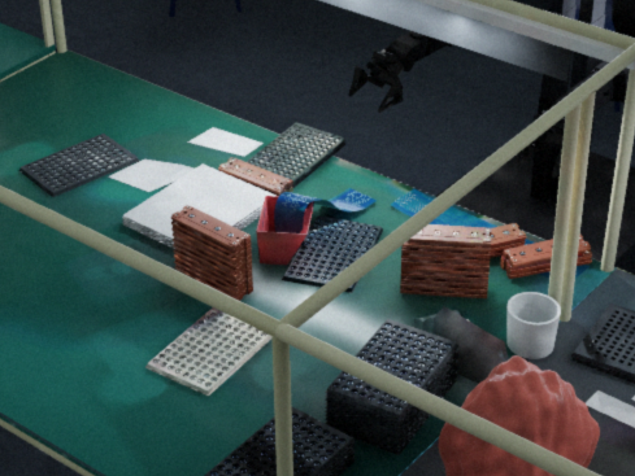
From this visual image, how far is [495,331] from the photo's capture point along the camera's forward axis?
322.9 cm

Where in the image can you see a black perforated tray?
[51, 174]

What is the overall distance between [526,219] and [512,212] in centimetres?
5.7

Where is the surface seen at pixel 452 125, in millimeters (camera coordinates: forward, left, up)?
(5407, -489, 409)

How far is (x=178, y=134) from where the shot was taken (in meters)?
3.923

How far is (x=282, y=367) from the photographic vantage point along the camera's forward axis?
235.1cm

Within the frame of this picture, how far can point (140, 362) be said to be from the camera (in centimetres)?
315.2

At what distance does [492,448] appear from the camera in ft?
8.799

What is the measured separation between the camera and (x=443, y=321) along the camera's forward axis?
306.4 centimetres

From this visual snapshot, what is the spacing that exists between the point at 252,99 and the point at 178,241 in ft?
7.484

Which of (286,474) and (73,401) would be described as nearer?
(286,474)

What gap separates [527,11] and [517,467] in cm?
105.3

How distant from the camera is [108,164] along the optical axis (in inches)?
149.02

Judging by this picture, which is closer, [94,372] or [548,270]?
[94,372]

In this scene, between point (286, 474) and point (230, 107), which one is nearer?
point (286, 474)

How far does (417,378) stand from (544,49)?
2.662 feet

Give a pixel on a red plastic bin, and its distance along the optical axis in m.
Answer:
[273, 254], 3.421 m

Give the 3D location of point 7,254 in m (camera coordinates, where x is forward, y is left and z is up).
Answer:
(3.480, 0.732, -0.040)

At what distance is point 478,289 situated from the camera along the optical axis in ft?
10.847
